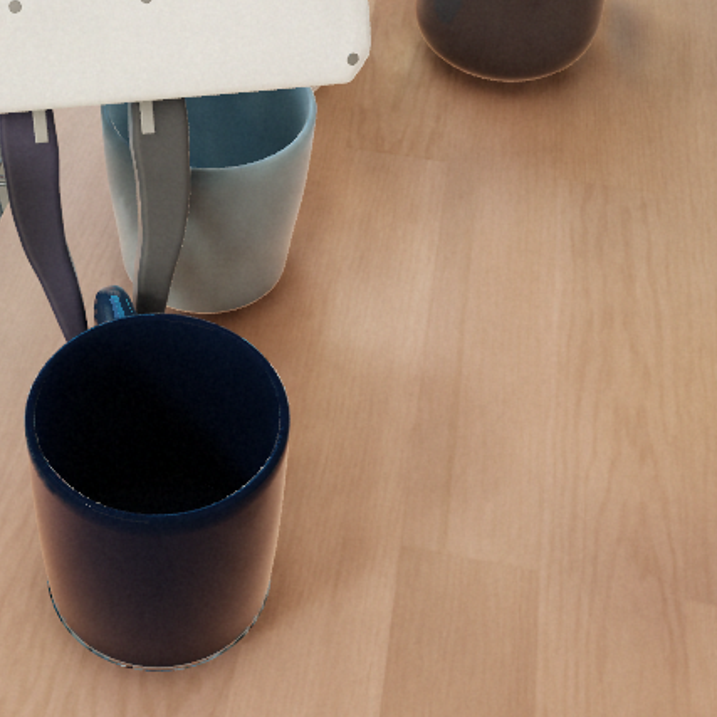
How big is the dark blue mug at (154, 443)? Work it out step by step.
Physical span ≈ 12.2 cm
Endpoints: (132, 666), (168, 314)
Apparent span = √((168 - 132)² + (666 - 314)²) = 354 px
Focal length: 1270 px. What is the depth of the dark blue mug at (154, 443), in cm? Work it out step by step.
Depth = focal length · physical span / apparent span = 1270 · 12.2 / 354 = 43.8 cm
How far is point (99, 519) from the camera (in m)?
0.38
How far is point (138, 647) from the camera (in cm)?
42.9
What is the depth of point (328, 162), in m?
0.63
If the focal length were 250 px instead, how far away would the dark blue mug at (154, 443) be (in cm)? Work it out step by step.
Depth = focal length · physical span / apparent span = 250 · 12.2 / 354 = 8.6 cm
